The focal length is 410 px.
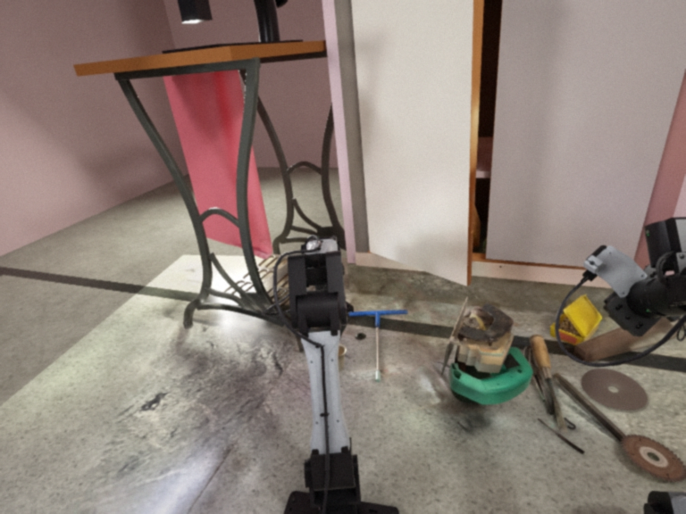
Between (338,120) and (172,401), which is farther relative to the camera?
(338,120)

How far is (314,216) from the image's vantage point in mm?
2057

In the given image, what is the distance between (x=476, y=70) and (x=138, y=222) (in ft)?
6.43

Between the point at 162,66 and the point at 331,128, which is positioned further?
the point at 331,128

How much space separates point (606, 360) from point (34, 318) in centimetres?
175.5

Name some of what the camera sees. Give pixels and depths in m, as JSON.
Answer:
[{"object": "long metal rod", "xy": [567, 384], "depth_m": 0.929}, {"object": "white cabinet door", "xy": [440, 103], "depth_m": 0.891}, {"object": "wooden handled chisel", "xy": [546, 366], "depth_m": 0.943}, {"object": "brown toothed circular saw blade", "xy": [653, 467], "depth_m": 0.736}]

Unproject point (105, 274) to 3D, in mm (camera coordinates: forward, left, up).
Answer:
(1684, 966, -71)

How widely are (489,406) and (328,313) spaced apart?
0.49 meters

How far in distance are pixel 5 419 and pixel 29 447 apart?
0.15 meters

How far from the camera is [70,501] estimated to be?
0.80 metres

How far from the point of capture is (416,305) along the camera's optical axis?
128.2 centimetres

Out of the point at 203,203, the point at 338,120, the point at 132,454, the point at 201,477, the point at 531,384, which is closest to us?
the point at 201,477

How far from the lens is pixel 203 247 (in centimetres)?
113.3

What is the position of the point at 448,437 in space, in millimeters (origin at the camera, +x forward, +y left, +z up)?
(848, -217, -371)

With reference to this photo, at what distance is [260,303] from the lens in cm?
113.7

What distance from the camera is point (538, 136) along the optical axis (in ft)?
3.21

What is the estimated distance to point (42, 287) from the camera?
64.12 inches

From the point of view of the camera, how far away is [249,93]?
2.811 ft
